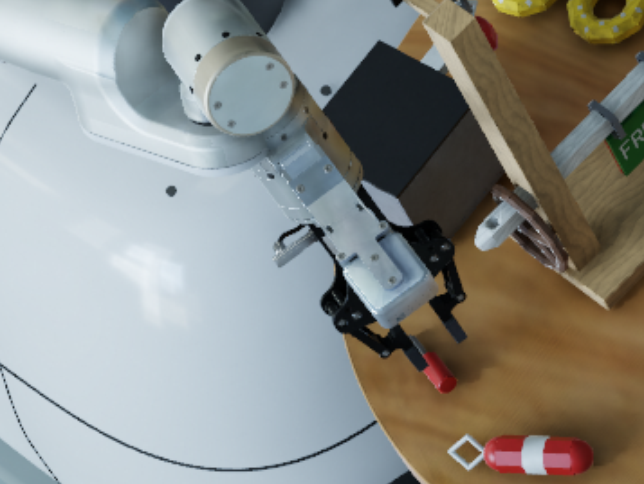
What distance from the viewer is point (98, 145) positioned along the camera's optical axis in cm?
511.4

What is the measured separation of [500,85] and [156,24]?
0.700 ft

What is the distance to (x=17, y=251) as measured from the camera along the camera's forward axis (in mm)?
5163

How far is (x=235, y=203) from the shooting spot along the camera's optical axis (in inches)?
199.39

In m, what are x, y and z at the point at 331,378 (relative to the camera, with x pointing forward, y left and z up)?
(5.110, -0.006, -0.097)

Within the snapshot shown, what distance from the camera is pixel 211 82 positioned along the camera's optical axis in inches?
169.02

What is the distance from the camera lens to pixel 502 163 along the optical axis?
4.45 m

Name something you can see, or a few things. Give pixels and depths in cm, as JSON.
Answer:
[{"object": "pretzel", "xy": [543, 237], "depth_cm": 444.9}]

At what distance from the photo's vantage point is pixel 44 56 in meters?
4.39

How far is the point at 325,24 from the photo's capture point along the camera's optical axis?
5102 mm

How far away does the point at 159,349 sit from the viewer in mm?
5107

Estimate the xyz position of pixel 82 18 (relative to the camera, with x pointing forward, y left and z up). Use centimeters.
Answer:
(436.4, 14.6, 13.6)

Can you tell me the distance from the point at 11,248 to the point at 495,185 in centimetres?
78.0
